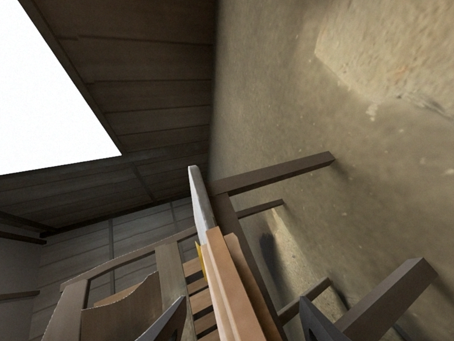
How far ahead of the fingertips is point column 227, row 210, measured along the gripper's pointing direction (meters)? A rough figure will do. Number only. 0.26
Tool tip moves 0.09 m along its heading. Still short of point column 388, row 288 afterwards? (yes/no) yes
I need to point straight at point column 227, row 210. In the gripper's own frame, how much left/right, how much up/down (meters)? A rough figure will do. 0.03 to the left / 0.04 down
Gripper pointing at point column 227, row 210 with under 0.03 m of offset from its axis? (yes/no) no
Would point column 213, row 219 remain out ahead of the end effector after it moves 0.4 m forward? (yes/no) no
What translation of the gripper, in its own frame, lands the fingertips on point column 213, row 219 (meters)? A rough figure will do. 0.06 to the left / 0.04 down / 0.21 forward
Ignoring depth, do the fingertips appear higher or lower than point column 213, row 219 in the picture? lower
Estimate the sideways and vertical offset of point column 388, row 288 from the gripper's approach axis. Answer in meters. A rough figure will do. 0.30 to the right / 0.19 down
